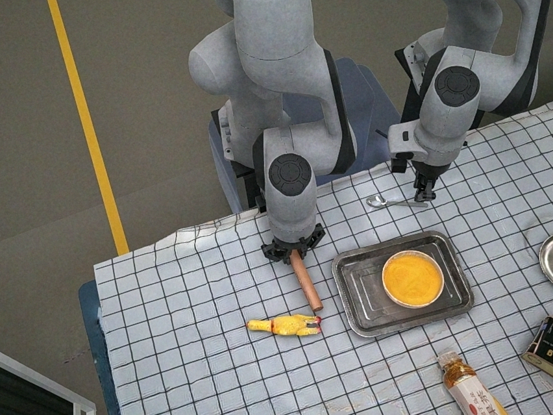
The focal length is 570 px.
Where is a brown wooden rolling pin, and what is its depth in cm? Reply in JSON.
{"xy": [300, 267], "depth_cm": 118.1}
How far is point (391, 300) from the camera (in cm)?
115.1
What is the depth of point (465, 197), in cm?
124.9
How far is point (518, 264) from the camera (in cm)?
116.3
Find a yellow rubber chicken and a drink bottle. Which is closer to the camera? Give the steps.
Yellow rubber chicken: at (291, 328), depth ≈ 111.8 cm
Drink bottle: at (465, 376), depth ≈ 101.0 cm
Comparison: 101.0 < 111.8
Answer: drink bottle
